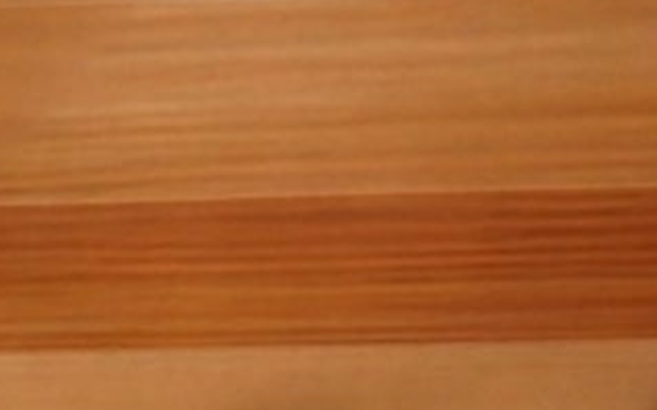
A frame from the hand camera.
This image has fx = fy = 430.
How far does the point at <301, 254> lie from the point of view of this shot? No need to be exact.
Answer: 0.08 metres
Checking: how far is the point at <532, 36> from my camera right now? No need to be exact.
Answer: 0.08 metres
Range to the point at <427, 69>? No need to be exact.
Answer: 0.08 metres
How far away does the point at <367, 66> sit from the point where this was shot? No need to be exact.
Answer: 0.07 metres
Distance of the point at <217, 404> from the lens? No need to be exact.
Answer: 0.09 metres
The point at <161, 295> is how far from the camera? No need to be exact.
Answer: 0.08 metres
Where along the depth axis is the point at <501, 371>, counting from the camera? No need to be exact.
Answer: 0.09 metres
